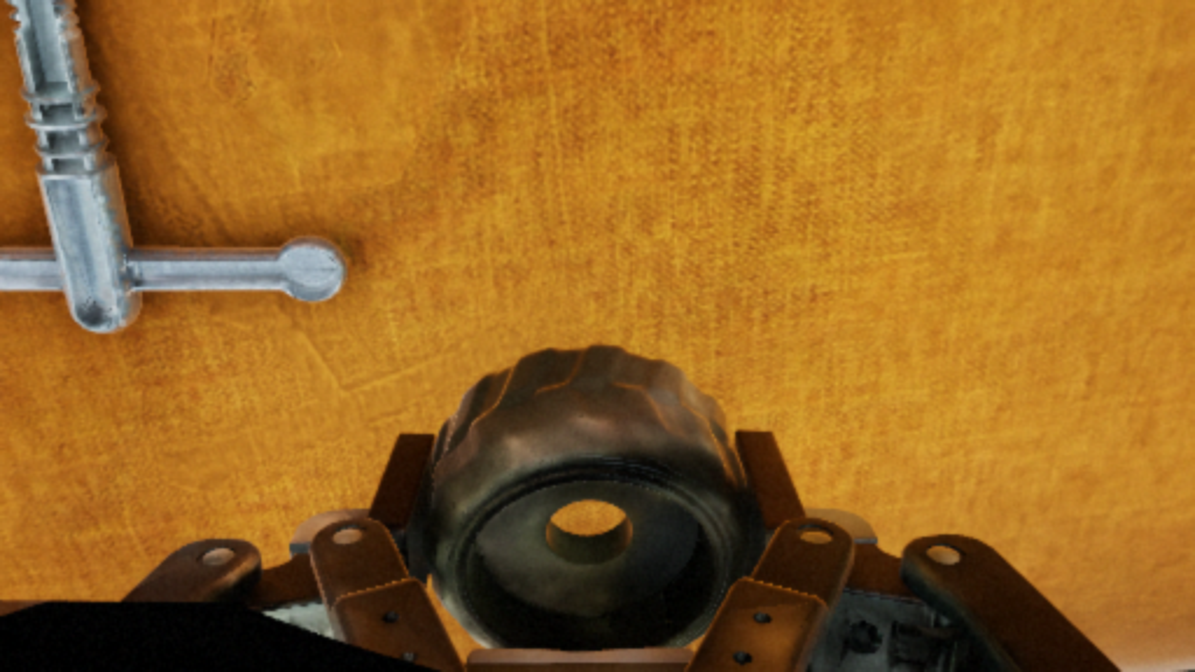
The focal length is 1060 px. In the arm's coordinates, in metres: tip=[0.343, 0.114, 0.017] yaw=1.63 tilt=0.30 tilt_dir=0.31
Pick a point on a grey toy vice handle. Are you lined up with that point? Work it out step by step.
Grey toy vice handle: pixel (64, 131)
Where the gripper would land: (567, 259)
Offset right in the image ≈ -0.113 m
Offset up in the image ≈ 0.044 m
Image right, in the arm's axes = (cos(yaw), sin(yaw)) = (cos(1.63), sin(1.63)) = (-0.059, 0.998)
Image up, in the arm's axes = (-sin(yaw), cos(yaw)) = (-0.998, -0.059)
Move = offset right × image right + offset up × image up = -0.113 × (-0.059, 0.998) + 0.044 × (-0.998, -0.059) = (-0.037, -0.115) m
New position = tip + move = (0.343, 0.114) + (-0.037, -0.115) = (0.306, -0.001) m
Length of the move = √((-0.037)² + (-0.115)²) = 0.121 m
Lined up (within 0.02 m)? 0.121 ≥ 0.02, so no
